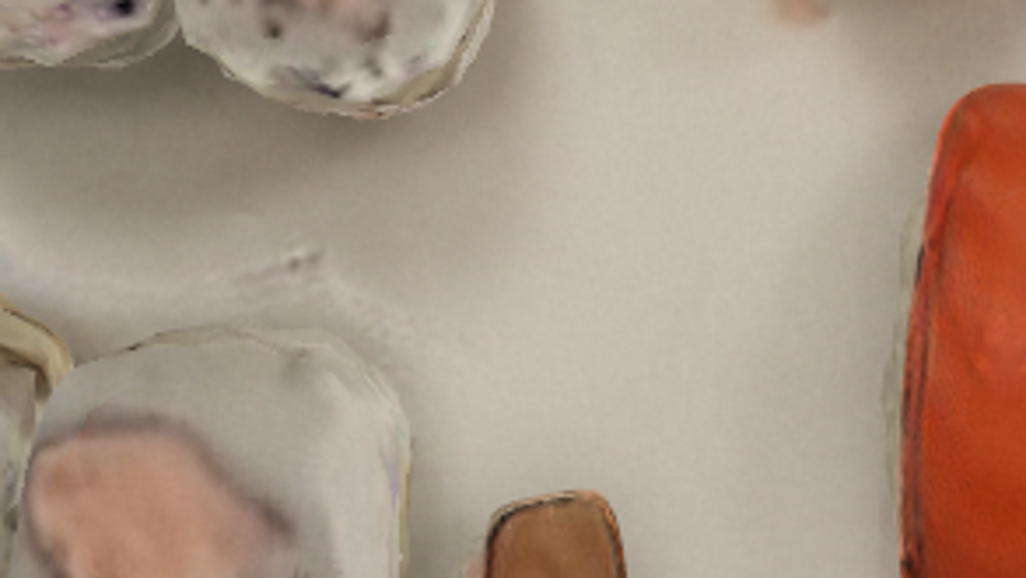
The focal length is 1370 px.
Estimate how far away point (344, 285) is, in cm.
17.8
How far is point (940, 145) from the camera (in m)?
0.163
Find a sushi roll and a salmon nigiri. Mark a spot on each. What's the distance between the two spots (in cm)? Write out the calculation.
Sushi roll: at (155, 565), depth ≈ 14.1 cm
Salmon nigiri: at (1017, 499), depth ≈ 15.0 cm
Difference in the image plane ≈ 9.2 cm
Depth difference = 15.0 − 14.1 = 0.9 cm
Total distance = √(difference in the image plane² + depth difference²) = √(9.2² + 0.9²) = 9.2 cm
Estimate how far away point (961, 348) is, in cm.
15.1
